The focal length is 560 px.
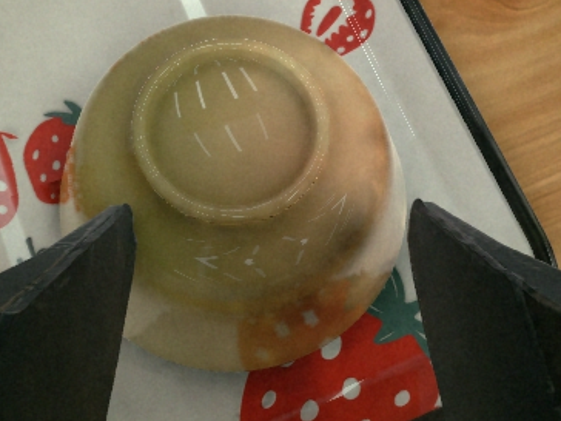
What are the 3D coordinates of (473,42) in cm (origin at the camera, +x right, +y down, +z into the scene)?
(8.4, -7.3, 24.5)

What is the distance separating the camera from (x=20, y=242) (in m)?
0.206

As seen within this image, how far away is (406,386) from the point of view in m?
0.196

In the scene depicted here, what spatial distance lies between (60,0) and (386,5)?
0.444 ft

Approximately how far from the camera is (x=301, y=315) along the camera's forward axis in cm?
17.1

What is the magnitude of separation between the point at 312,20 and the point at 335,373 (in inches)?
5.65

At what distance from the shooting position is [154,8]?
0.235 m

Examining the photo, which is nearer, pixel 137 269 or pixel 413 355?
pixel 137 269

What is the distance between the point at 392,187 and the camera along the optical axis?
0.584ft

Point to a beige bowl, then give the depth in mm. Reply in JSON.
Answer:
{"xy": [261, 114], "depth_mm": 159}

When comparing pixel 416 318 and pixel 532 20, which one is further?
pixel 532 20

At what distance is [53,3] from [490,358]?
0.218 m

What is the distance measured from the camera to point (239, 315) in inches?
6.34

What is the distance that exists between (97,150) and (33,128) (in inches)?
2.95

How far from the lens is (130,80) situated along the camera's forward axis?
0.539 ft

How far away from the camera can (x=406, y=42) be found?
0.746ft

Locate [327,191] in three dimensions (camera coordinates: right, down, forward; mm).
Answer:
(13, -5, 158)

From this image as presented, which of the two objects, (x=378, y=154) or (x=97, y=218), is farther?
(x=378, y=154)
